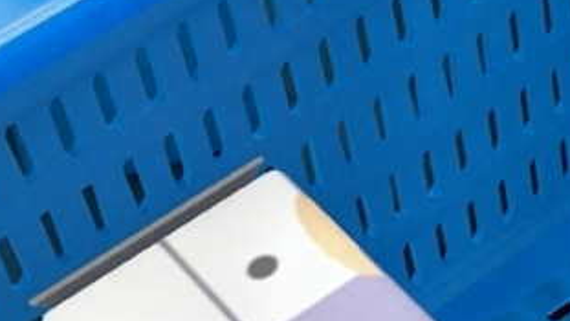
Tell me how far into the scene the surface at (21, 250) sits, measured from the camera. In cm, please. 27.5
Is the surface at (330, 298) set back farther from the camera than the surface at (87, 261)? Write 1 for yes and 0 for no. 0
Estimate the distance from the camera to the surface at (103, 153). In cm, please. 27.6
